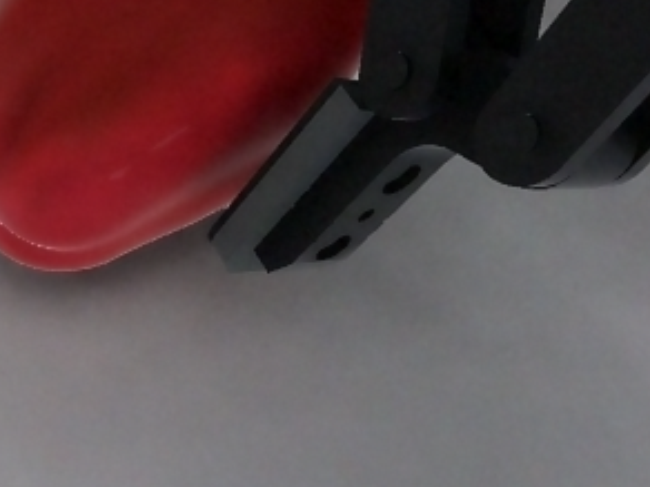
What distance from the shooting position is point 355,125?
12.0cm

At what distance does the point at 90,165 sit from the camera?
123mm

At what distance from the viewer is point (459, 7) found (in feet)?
0.358

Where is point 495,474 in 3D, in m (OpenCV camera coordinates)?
(0.032, 0.046, 0.169)

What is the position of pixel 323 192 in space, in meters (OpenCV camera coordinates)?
(-0.001, -0.007, 0.126)

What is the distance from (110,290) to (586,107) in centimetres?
9.6

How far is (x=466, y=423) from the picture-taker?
0.569 feet

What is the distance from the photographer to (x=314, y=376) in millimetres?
166

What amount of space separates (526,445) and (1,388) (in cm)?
10.6

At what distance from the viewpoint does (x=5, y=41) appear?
0.422 feet

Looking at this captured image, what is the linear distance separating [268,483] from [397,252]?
0.068 meters

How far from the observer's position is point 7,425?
0.133 metres

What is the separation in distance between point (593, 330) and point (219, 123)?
0.370 feet

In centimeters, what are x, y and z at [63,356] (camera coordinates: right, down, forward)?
(-4.9, 2.1, 14.6)

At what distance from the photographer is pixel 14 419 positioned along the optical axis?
135 mm

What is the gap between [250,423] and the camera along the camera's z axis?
0.503 feet
